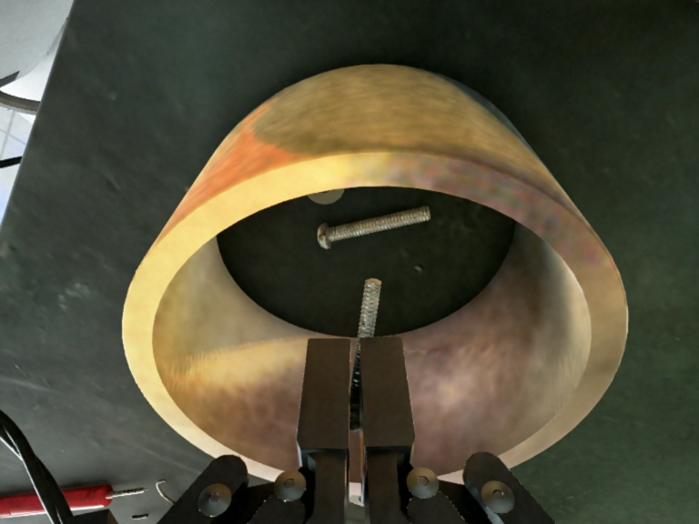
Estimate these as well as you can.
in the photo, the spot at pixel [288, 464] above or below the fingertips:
Below
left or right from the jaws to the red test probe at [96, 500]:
Left
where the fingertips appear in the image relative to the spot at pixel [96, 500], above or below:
Above
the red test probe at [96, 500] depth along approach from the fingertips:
3 centimeters
